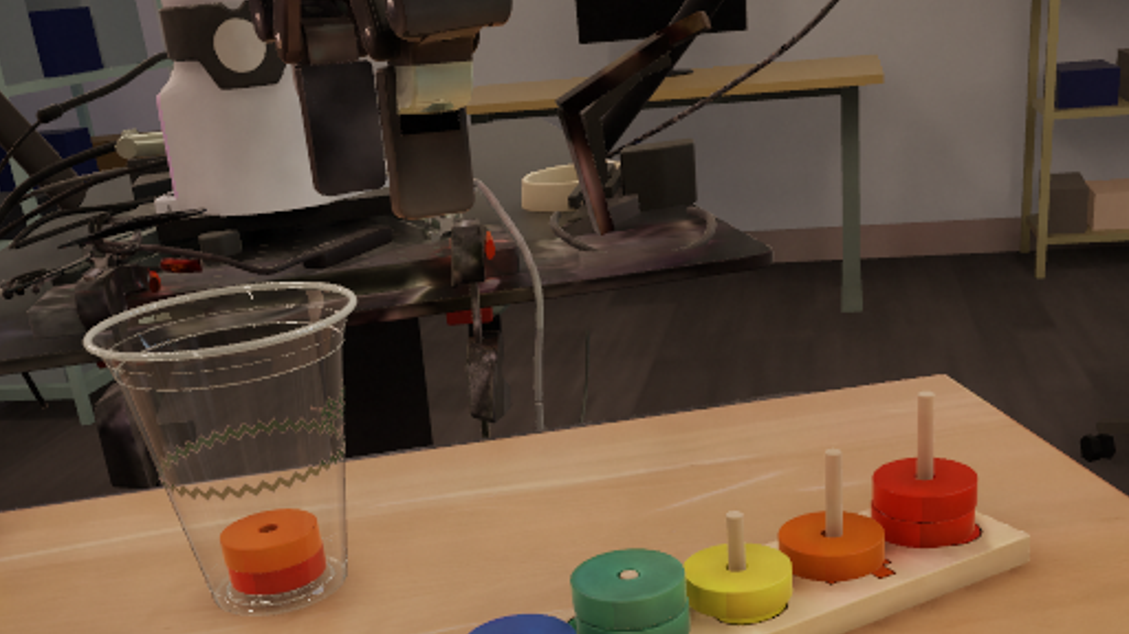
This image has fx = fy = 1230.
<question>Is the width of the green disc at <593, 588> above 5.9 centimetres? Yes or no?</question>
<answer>no</answer>
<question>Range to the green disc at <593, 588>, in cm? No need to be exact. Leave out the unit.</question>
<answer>38</answer>
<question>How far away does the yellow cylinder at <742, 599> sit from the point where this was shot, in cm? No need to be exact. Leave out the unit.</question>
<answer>40</answer>
